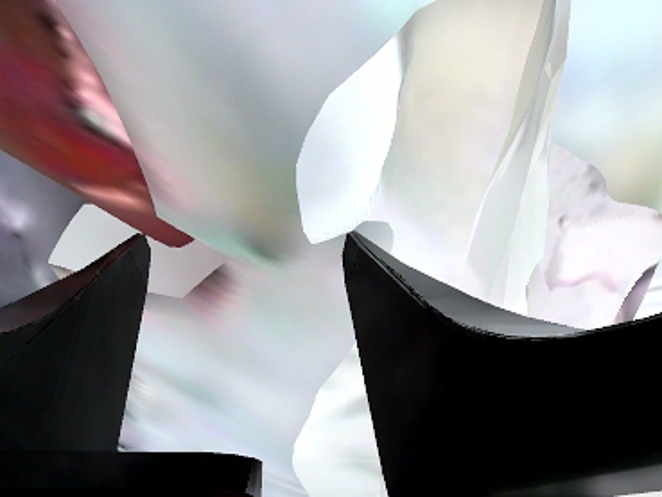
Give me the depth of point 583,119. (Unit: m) 0.162 meters
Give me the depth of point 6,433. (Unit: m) 0.063 meters
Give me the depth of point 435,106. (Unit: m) 0.131 meters
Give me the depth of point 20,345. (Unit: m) 0.067 meters
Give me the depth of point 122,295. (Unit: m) 0.117 meters
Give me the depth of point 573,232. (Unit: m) 0.169 meters
